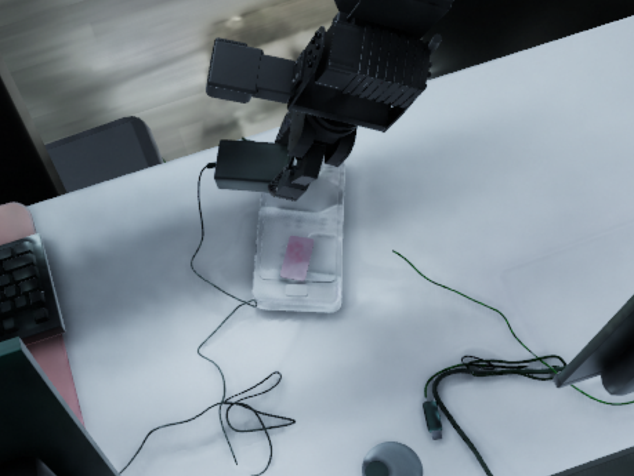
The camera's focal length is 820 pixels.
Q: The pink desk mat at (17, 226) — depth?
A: 104.2 cm
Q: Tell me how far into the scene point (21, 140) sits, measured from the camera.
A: 128.3 cm
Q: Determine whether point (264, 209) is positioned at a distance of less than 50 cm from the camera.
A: no
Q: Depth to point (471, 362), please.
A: 94.8 cm
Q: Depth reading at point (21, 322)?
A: 95.2 cm
